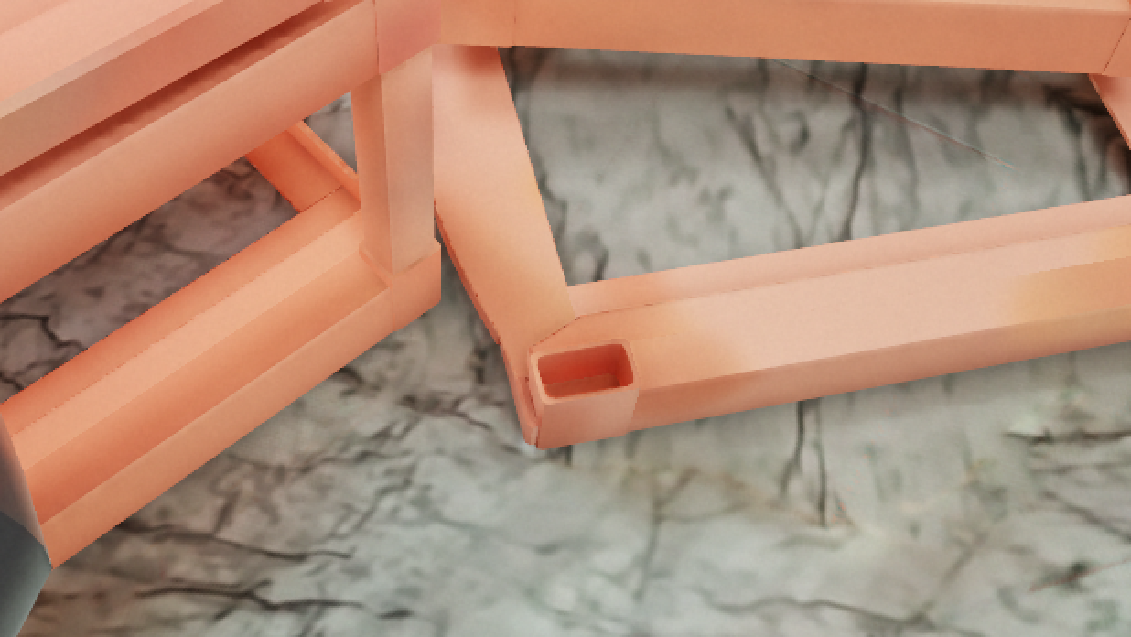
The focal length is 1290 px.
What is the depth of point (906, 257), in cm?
56.8
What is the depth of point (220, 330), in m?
0.519
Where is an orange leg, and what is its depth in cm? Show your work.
Position in the image: (399, 193)
Edge pixels: (357, 161), (433, 159)
Size in pixels = √((433 − 357)² + (161 − 159)²) = 76 px
True size ≈ 2.9 cm
Distance from the camera = focal length × true size ÷ size in pixels = 1290 × 2.9 ÷ 76 = 49.2 cm
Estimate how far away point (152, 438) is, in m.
0.494
